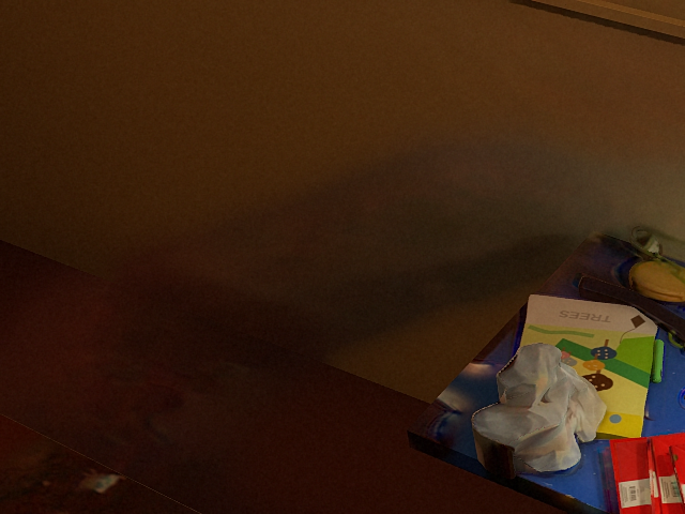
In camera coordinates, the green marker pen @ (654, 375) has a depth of 288 centimetres.
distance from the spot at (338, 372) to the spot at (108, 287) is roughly 54 centimetres
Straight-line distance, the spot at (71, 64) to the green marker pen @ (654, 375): 132 centimetres.
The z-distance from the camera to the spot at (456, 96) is 316 centimetres.
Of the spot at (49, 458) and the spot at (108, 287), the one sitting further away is the spot at (108, 287).
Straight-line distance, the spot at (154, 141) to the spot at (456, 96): 73 centimetres.
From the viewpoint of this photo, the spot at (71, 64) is 371 centimetres away.
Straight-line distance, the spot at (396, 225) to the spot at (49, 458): 67 centimetres.
